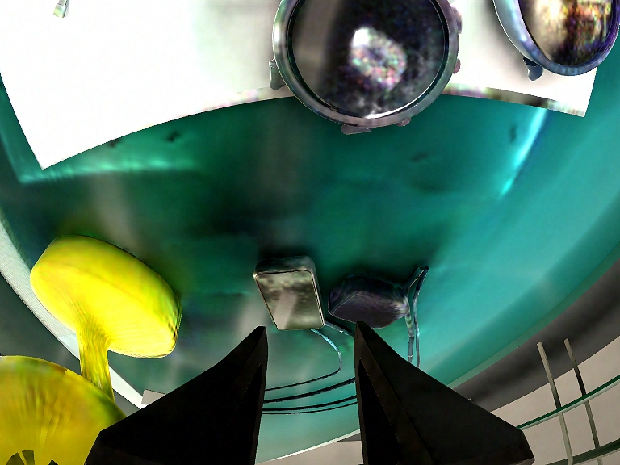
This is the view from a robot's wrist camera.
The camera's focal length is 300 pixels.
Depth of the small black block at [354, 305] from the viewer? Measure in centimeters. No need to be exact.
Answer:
13 cm
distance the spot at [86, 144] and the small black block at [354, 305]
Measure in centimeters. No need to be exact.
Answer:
13 cm
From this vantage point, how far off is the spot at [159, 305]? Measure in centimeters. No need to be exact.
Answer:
13 cm
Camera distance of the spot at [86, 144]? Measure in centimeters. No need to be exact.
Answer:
8 cm
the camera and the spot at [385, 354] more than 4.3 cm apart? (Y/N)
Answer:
Y
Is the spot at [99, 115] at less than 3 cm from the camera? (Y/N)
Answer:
N
